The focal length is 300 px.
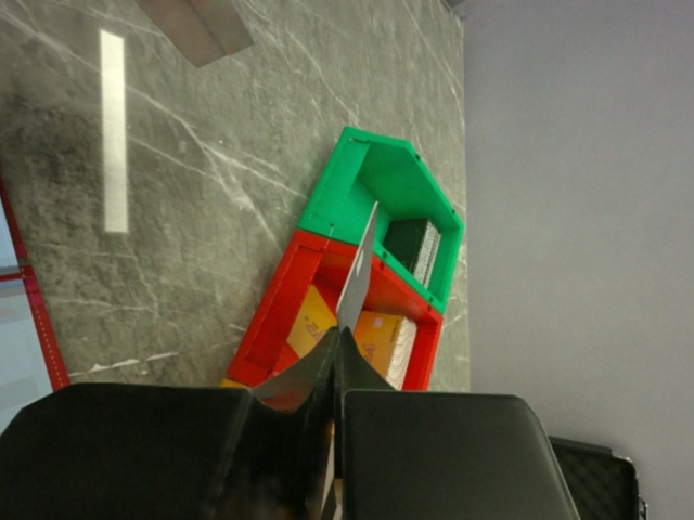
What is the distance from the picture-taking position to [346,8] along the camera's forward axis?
34.3 centimetres

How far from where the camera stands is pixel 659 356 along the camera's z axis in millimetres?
383

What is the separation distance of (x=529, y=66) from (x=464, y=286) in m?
0.39

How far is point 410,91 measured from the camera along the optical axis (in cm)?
43.5

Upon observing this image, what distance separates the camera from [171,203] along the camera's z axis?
0.21 metres

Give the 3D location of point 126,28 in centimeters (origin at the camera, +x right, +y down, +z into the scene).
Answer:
(-13.9, -14.6, 19.9)

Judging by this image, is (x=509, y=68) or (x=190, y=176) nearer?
(x=190, y=176)

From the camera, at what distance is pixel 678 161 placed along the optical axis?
371 mm

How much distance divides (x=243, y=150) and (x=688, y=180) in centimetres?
52.7

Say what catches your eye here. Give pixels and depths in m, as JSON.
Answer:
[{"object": "cards", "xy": [403, 366], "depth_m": 0.310}, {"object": "green storage bin", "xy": [348, 184], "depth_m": 0.273}]

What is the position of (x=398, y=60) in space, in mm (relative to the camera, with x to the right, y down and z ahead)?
(72, -274, 415)

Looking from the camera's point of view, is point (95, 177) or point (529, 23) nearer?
point (95, 177)

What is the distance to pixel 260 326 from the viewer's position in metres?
0.22

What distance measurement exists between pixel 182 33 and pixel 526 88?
0.57 metres

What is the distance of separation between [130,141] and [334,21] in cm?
25.6

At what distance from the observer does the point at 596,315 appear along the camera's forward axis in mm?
429

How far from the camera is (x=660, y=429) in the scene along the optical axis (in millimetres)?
382

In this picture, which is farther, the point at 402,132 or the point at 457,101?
the point at 457,101
